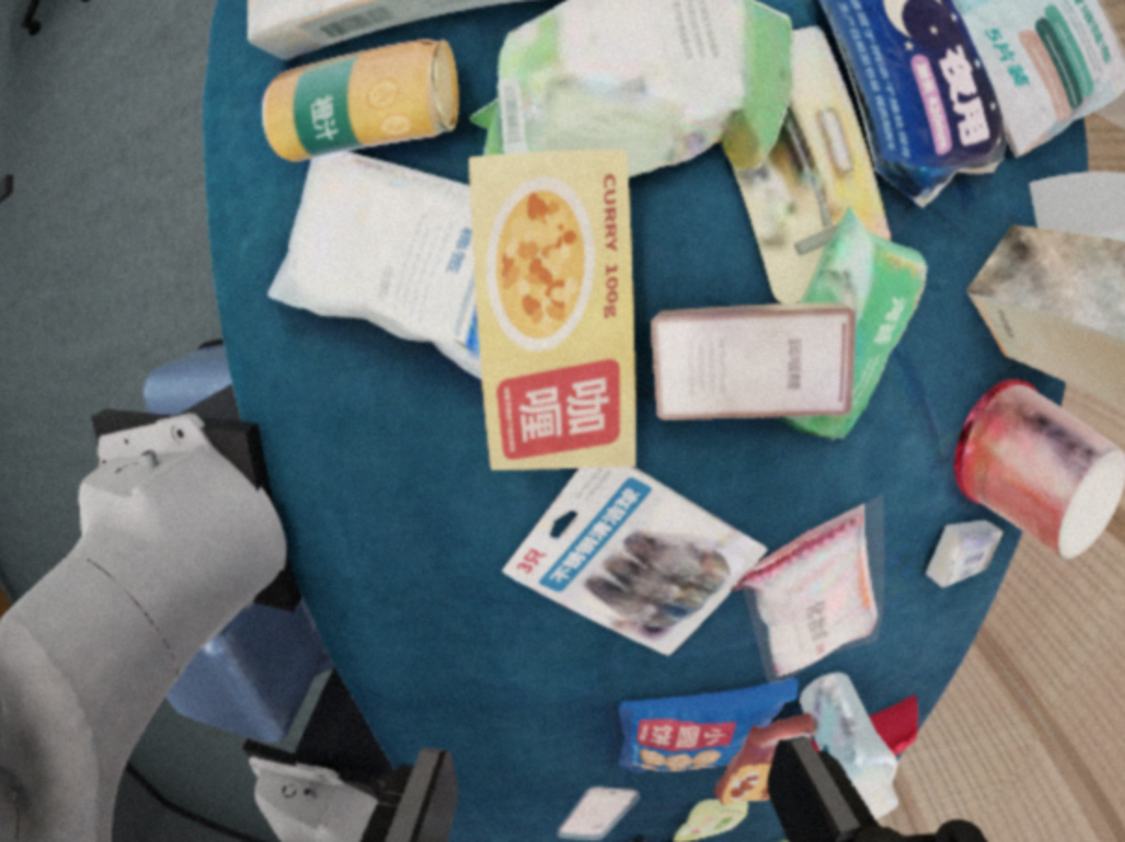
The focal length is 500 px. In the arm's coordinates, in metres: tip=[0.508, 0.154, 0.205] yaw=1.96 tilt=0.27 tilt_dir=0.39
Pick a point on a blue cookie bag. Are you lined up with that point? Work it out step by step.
Blue cookie bag: at (679, 722)
Spot straight below the gripper: (592, 436)
Offset right in the image ≈ 0.085 m
Offset up in the image ≈ -0.285 m
Image right, in the arm's axes = (cos(yaw), sin(yaw)) = (cos(1.96), sin(1.96)) = (-0.379, 0.925)
Image up, in the arm's axes = (-sin(yaw), cos(yaw)) = (-0.925, -0.379)
Move = offset right · image right + offset up · image up = 0.085 · (-0.379, 0.925) + (-0.285) · (-0.925, -0.379) = (0.231, 0.187) m
Goal = tip + move = (0.508, 0.154) + (0.231, 0.187) = (0.739, 0.341) m
Length of the move = √(0.231² + 0.187²) = 0.297 m
Lined up (within 0.02 m)? 0.297 ≥ 0.02, so no
